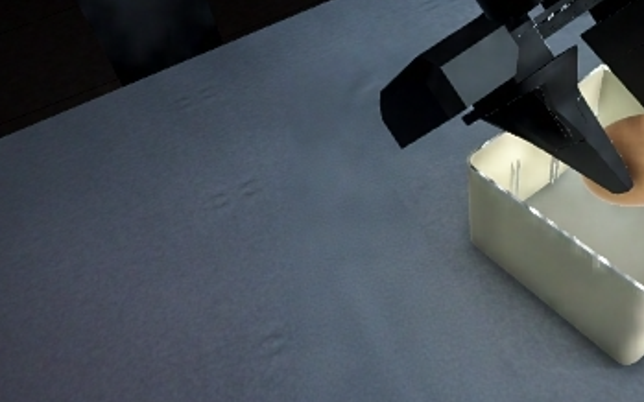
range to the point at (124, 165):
489 mm.
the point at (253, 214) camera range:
425 mm.
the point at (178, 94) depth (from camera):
538 mm.
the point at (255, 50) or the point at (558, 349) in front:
The point at (558, 349).
